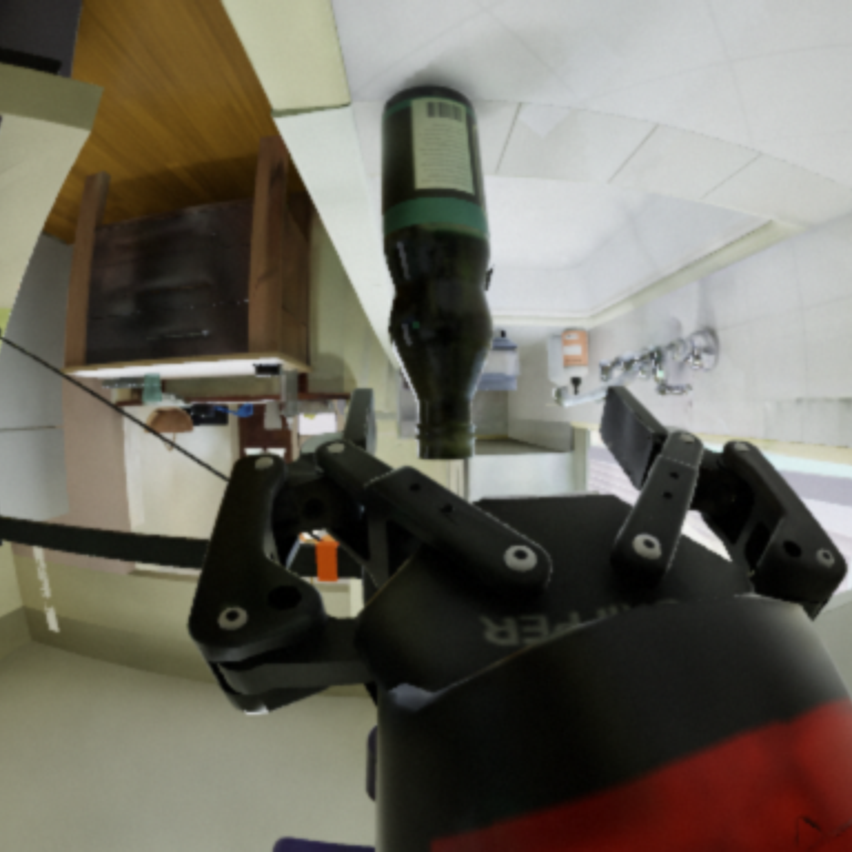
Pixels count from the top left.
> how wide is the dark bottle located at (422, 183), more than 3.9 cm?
Yes.
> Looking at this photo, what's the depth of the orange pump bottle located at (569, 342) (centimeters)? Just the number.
111.2
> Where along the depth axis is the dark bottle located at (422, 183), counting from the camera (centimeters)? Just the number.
23.4
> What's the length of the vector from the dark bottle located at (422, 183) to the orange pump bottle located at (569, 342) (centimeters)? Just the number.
98.3
